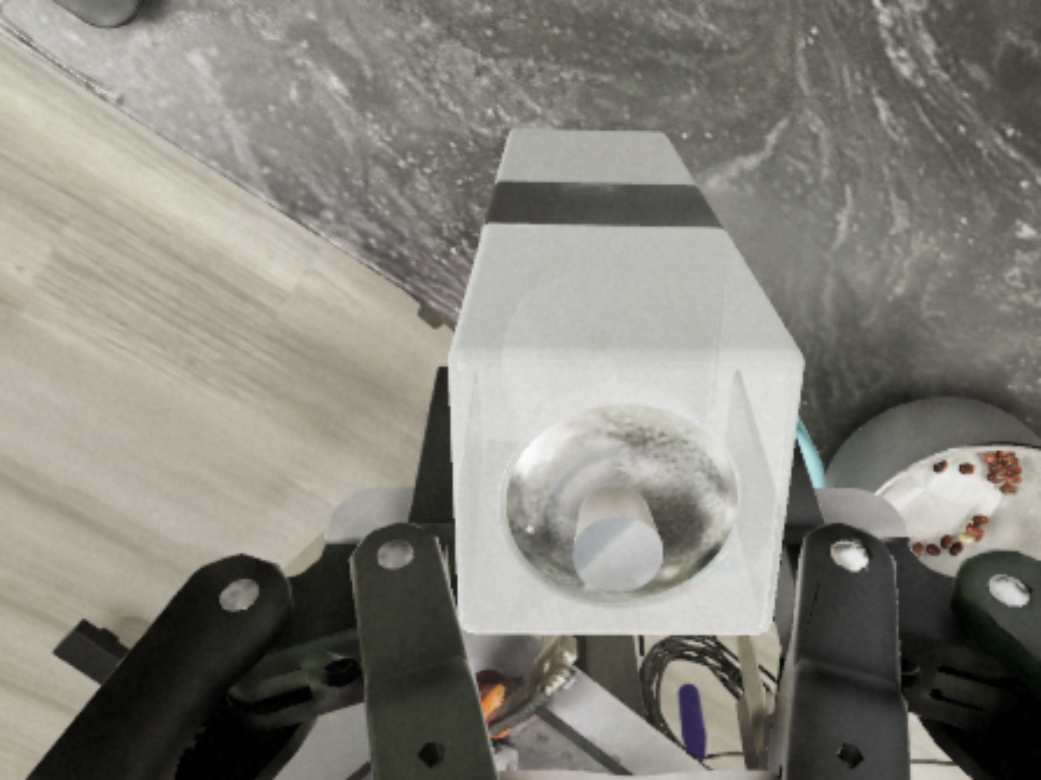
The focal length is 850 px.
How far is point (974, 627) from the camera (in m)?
0.104
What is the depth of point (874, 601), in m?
0.104
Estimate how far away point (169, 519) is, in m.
1.477
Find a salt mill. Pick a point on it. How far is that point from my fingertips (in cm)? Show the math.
Where the fingertips would meet: at (605, 406), depth ≈ 15.7 cm
Salt mill: at (680, 339), depth ≈ 11.2 cm
Ahead = object depth - fingertip depth = 11.2 - 15.7 = -4.5 cm
Right of the fingertips ≈ 0.8 cm
Down from the fingertips ≈ -1.5 cm
Straight-line distance = sqrt(ahead^2 + right^2 + down^2) = sqrt((-4.5)^2 + 0.8^2 + (-1.5)^2) = 4.8 cm
